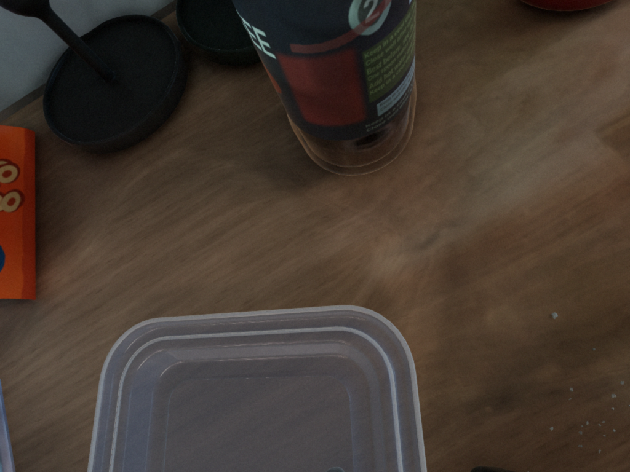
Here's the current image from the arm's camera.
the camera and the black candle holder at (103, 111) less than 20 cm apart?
No.

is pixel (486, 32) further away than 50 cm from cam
No.

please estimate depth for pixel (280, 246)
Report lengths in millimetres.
It's 207 mm away.

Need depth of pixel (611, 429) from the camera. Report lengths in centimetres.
15.1 cm from the camera.

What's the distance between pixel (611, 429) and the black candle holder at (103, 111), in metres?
roughly 0.319 m

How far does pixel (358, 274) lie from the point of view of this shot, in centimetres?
19.3 cm or so.

